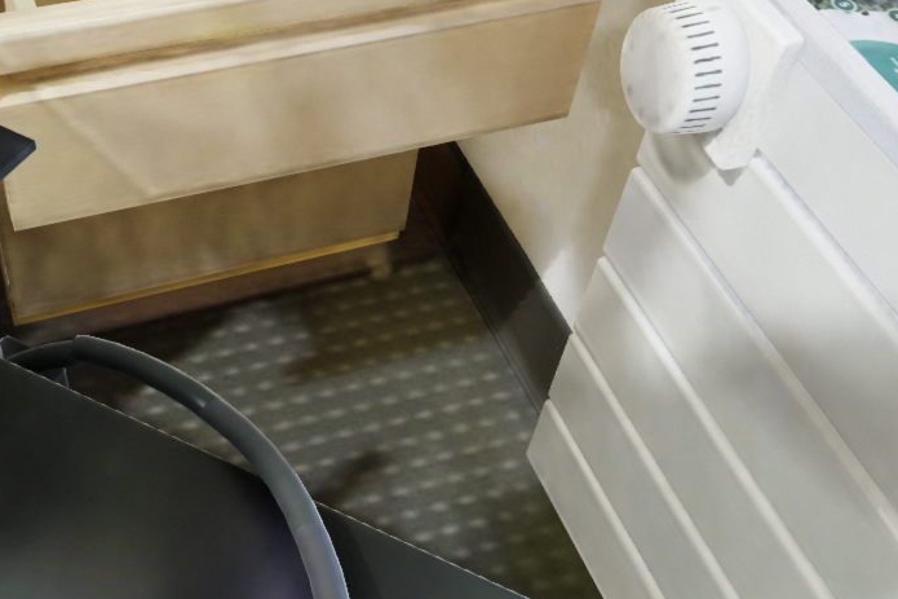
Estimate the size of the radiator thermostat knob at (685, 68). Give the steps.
Actual span ≈ 6.1 cm
Edge pixels: (677, 1), (694, 133)
Apparent span = √((694 - 677)² + (133 - 1)²) = 133 px
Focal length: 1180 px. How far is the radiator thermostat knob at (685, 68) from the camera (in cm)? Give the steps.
Distance from the camera = focal length × actual span / apparent span = 1180 × 6.1 / 133 = 54.1 cm
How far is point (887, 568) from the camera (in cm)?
54.7
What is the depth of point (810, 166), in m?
0.537
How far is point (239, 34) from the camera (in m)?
0.666
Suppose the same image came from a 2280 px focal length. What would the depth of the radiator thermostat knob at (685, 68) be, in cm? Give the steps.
Distance from the camera = focal length × actual span / apparent span = 2280 × 6.1 / 133 = 104.6 cm
